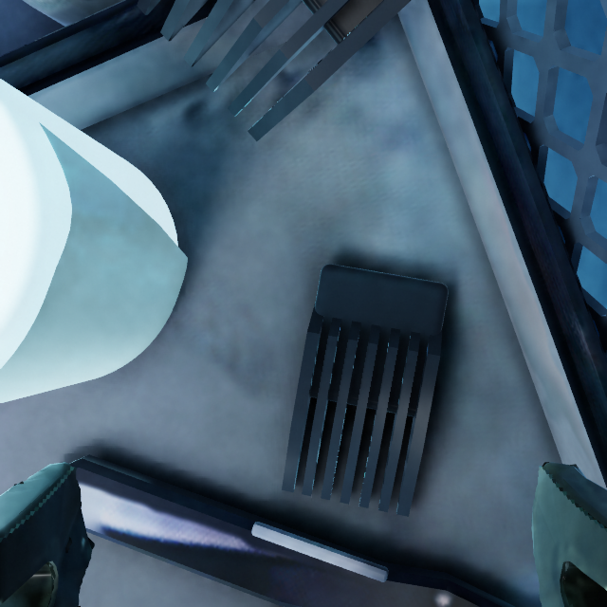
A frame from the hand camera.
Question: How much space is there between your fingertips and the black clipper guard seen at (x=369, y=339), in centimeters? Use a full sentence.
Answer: From the end effector fingertips to the black clipper guard seen at (x=369, y=339) it is 7.4 cm.

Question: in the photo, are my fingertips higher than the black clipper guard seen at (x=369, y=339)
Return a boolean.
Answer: False.

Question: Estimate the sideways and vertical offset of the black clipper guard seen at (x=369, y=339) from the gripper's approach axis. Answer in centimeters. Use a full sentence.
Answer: Aligning the claw with the black clipper guard seen at (x=369, y=339) in the gripper frame takes 1.6 cm right and 1.2 cm down.

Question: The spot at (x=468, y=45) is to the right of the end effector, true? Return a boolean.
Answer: True

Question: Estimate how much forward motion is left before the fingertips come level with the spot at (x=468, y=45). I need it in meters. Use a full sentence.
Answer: The forward distance from the fingertips along the approach axis to the spot at (x=468, y=45) is 0.082 m.

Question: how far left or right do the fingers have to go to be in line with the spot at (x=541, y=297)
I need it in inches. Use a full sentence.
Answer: The TCP must translate sideways to align with the spot at (x=541, y=297), by 2.1 in right.

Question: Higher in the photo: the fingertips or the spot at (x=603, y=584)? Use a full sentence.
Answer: The fingertips are higher in the photo.

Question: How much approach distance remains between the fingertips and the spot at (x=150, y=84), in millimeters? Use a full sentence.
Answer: The approach-axis offset between the TCP and the spot at (x=150, y=84) is 111 mm.

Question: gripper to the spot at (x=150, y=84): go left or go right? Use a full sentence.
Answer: From the hand's current position, the spot at (x=150, y=84) is to the left.

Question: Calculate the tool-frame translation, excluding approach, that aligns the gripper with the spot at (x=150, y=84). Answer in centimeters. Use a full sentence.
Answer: The in-plane displacement from the gripper axis to the spot at (x=150, y=84) amounts to 4.2 cm left and 4.4 cm up.

